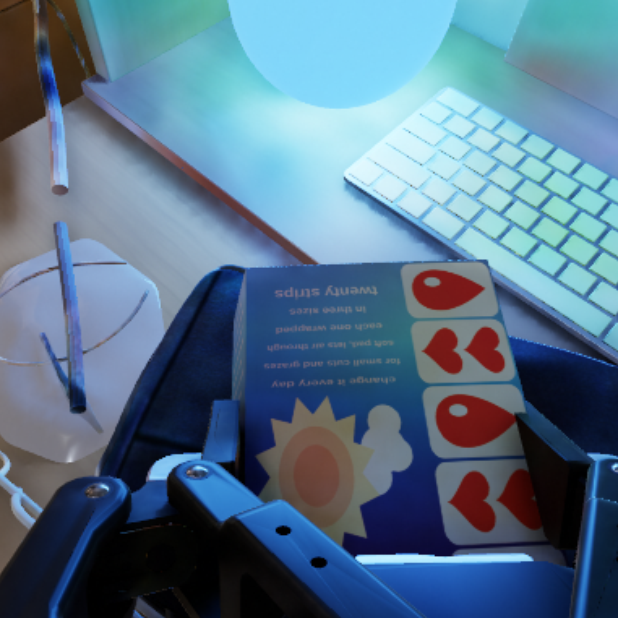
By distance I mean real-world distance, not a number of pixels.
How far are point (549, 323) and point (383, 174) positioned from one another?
135 millimetres

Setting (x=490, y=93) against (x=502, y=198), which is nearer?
(x=502, y=198)

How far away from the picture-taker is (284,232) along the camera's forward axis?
1.148 ft

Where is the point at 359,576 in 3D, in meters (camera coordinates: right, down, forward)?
(0.007, 0.037, 0.080)

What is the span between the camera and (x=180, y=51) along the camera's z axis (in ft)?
1.428

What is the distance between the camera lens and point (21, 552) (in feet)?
0.287

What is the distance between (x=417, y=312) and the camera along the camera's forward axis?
16.8 centimetres

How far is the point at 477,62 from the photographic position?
17.56 inches

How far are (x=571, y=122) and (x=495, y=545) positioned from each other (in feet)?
1.197

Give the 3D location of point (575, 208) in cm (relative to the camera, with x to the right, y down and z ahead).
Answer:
(16.1, -6.1, 35.9)

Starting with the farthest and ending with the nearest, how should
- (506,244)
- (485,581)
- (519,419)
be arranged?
(506,244) > (519,419) > (485,581)

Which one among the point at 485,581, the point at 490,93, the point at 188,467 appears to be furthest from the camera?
the point at 490,93

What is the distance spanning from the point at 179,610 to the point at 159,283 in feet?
0.590

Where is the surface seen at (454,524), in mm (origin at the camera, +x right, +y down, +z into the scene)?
(34, 51, 137)

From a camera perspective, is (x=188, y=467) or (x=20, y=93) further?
(x=20, y=93)

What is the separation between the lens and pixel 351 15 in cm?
30.8

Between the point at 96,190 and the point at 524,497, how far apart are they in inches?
12.79

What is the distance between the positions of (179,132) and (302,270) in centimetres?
25.8

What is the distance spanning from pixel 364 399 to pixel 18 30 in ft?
2.117

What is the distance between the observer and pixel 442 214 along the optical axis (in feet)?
1.162

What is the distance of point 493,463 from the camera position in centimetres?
14.6

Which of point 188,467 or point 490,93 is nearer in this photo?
point 188,467

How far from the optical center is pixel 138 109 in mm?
399
